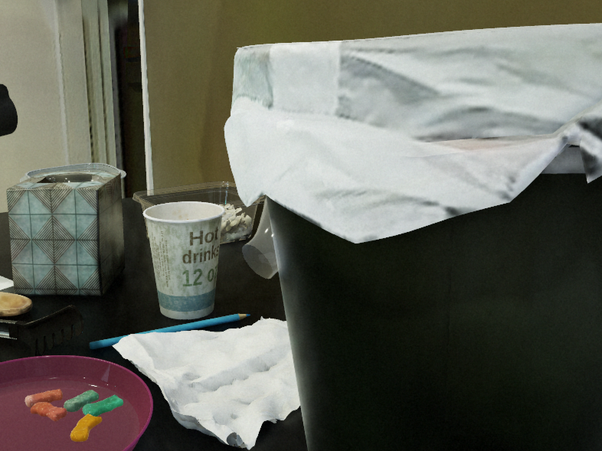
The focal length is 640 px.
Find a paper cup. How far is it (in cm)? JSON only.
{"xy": [190, 261], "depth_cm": 66.5}
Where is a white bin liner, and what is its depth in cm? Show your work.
Location: (494, 113)
Edge pixels: (457, 30), (469, 212)
Apparent span = sqrt((469 - 457)^2 + (212 - 30)^2) = 182 px
Actual span: about 6.6 cm
Depth = focal length * actual span / apparent span = 640 * 6.6 / 182 = 23.2 cm
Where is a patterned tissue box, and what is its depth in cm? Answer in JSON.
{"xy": [49, 235], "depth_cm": 74.6}
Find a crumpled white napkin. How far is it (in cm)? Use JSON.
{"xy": [237, 400], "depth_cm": 50.5}
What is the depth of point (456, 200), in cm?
23.4
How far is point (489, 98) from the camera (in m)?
0.226
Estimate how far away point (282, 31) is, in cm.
122.7
